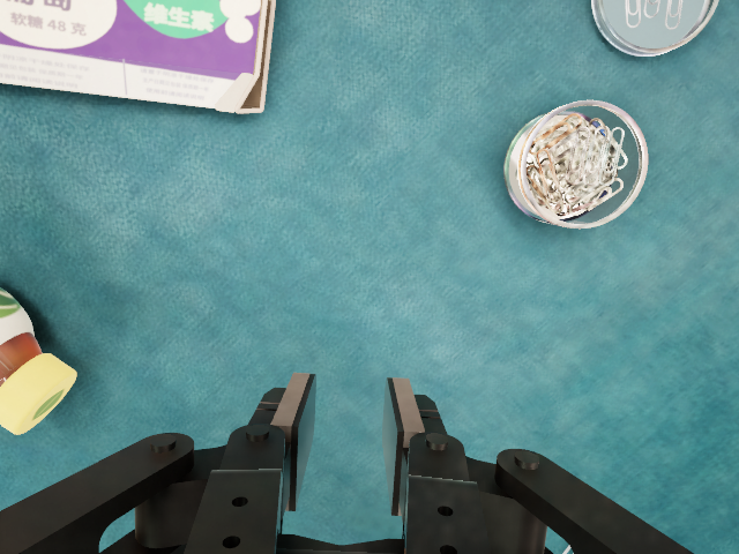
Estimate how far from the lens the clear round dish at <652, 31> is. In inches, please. ~9.9 inches
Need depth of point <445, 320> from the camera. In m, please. ~0.283 metres
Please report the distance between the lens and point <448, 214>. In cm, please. ~27.2 centimetres
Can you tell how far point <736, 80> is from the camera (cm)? ~25.8 centimetres
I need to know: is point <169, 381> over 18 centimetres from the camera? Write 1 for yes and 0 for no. 1
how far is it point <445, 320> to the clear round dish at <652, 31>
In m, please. ~0.184 metres
